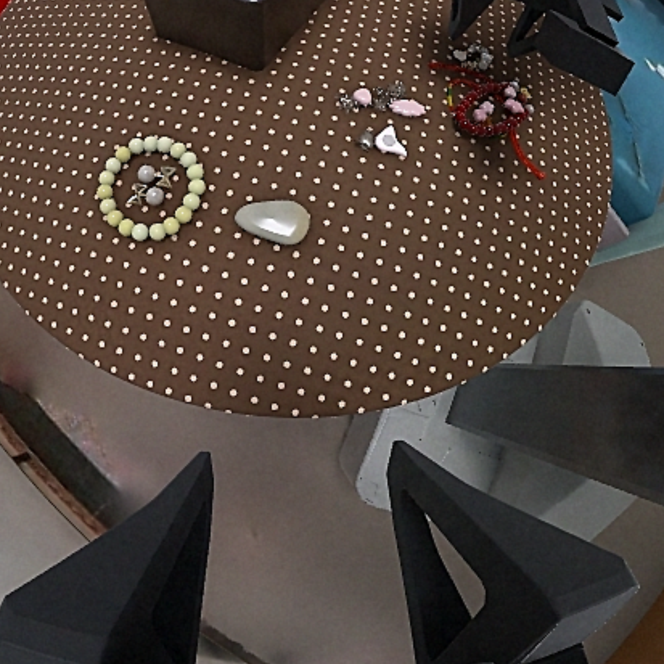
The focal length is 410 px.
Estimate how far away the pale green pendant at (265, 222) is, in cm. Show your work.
Real size ≈ 4.2 cm
Endpoints: (236, 222), (310, 222)
Size in pixels = 310 - 236 = 74 px
Depth = focal length × real size / size in pixels = 410 × 4.2 / 74 = 23.3 cm
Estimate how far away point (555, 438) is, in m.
0.382
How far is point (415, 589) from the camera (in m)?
0.085
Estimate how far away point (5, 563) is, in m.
0.573
